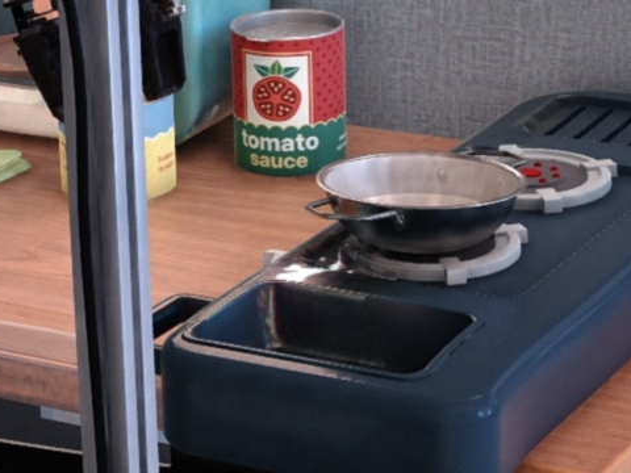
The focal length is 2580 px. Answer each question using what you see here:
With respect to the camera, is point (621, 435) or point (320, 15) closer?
point (621, 435)

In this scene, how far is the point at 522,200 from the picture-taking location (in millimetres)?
1271

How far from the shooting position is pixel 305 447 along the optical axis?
1.07 meters

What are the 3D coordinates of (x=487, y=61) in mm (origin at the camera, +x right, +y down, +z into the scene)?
(100, -102, 1509)

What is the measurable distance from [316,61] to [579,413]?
14.54 inches

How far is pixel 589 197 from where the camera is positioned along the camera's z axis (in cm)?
128.1

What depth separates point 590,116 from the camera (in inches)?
55.95

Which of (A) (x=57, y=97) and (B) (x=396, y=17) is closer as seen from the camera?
(A) (x=57, y=97)

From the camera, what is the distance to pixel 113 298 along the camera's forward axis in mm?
878

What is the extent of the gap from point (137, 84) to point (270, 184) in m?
0.59

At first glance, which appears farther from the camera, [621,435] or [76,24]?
[621,435]

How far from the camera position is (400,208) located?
116.2cm

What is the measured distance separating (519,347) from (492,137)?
299mm

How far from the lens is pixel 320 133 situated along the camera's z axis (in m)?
1.46

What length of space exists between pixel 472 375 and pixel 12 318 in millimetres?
290

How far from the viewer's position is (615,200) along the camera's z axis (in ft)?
4.22

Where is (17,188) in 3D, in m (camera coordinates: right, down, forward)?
(-0.168, -0.027, 1.453)
